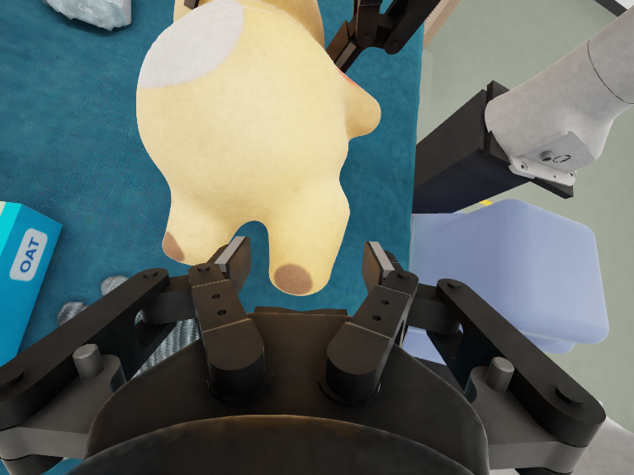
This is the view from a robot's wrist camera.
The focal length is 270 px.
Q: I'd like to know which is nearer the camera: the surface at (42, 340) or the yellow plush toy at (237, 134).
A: surface at (42, 340)
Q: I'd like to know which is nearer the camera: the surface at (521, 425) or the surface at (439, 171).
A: surface at (521, 425)
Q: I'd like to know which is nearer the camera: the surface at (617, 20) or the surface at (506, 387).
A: surface at (506, 387)
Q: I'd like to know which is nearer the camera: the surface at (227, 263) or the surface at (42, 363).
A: surface at (42, 363)
